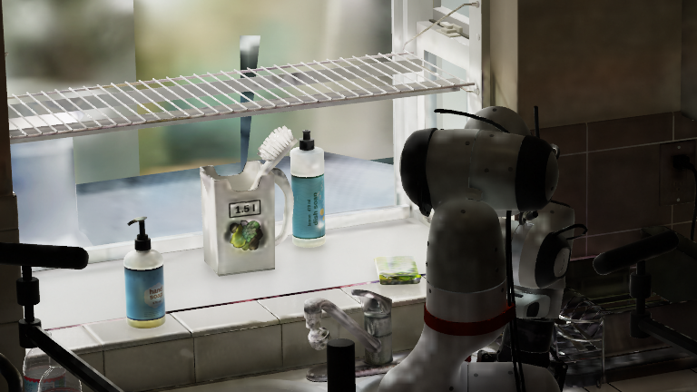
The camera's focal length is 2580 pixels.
For this image, determine the depth of the white dish brush near [281, 137].
1. 8.74 m 2. 4.49 m 3. 17.02 m 4. 2.31 m
Answer:
2.
am i right that the point at [633, 273] is further from camera than the dish soap bottle near [305, 202]
1. No 2. Yes
Answer:
1.
what depth is the point at [673, 284] at
1. 4.42 m 2. 15.81 m 3. 8.36 m
Answer:
1.
I'd like to know which is nearer the camera: the point at [388, 375] or the white container near [243, 221].
1. the white container near [243, 221] 2. the point at [388, 375]
Answer:
2.
Which has more distance from the camera: the point at [431, 158] or the point at [620, 339]?
1. the point at [620, 339] 2. the point at [431, 158]
Answer:
1.
